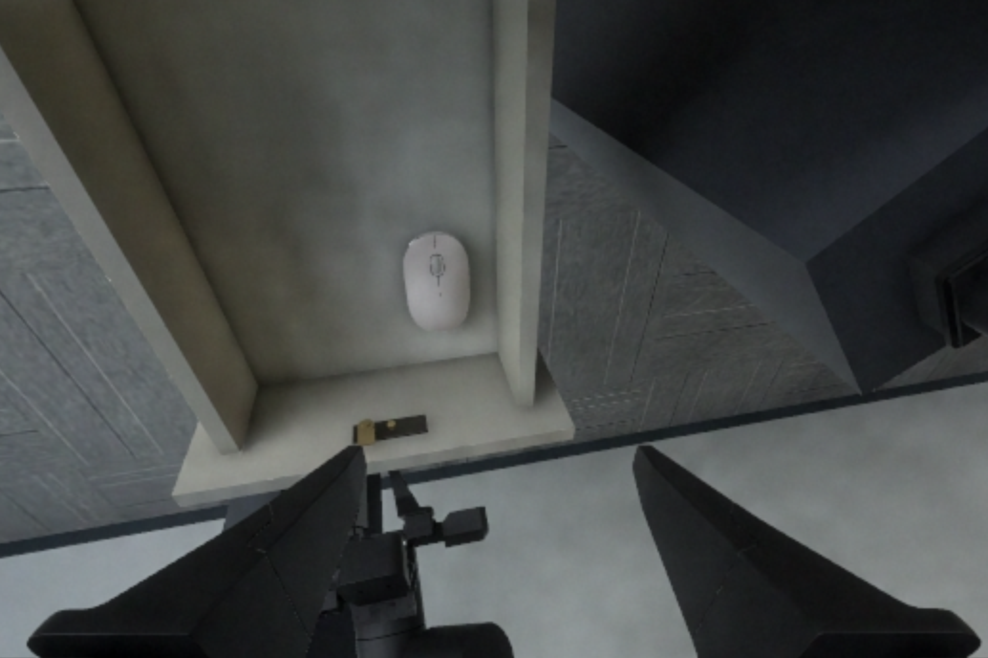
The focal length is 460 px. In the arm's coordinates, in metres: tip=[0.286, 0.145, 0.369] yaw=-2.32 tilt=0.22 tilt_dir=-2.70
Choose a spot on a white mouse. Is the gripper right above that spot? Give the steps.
White mouse: pixel (448, 270)
Where the gripper would land: (418, 167)
Gap right in the picture ≈ 0.015 m
Gap up in the picture ≈ -0.078 m
Picture right, in the arm's axes = (cos(yaw), sin(yaw)) = (cos(-2.32), sin(-2.32)) = (-0.681, -0.732)
Picture up, in the arm's axes = (-sin(yaw), cos(yaw)) = (0.732, -0.681)
Move = gap right · picture right + gap up · picture up = 0.015 · (-0.681, -0.732) + (-0.078) · (0.732, -0.681) = (-0.067, 0.042) m
Target = tip + move = (0.286, 0.145) + (-0.067, 0.042) = (0.219, 0.187) m
Distance to move = √((-0.067)² + 0.042²) = 0.079 m
Lined up (within 0.02 m)? 0.079 ≥ 0.02, so no
